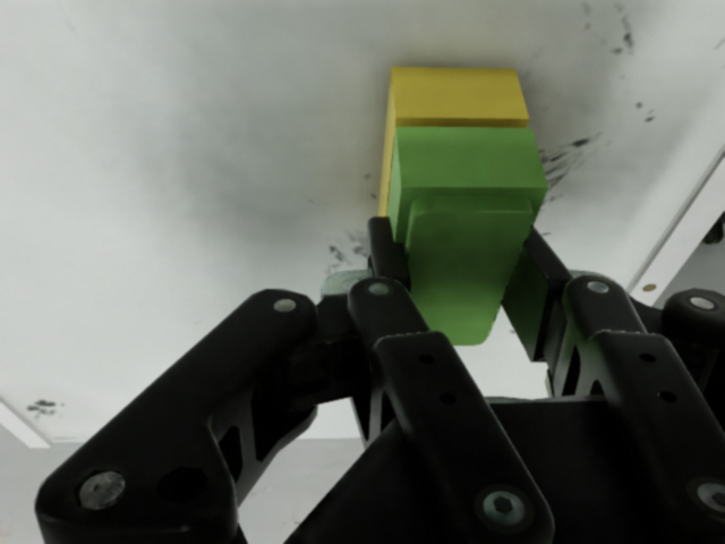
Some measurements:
The distance between the lens and the green block at (446,218) is 13.0 centimeters.
The distance between the lens and the surface at (723,110) is 16.7 centimeters.
The distance between the lens and the surface at (104,172) is 18.0 centimeters.
The distance between the lens and the surface at (555,499) is 7.7 centimeters.
The distance between the lens and the surface at (16,297) is 23.3 centimeters.
The distance between the lens and the surface at (47,194) is 18.7 centimeters.
The z-distance from the camera to the surface at (370,354) is 10.2 centimeters.
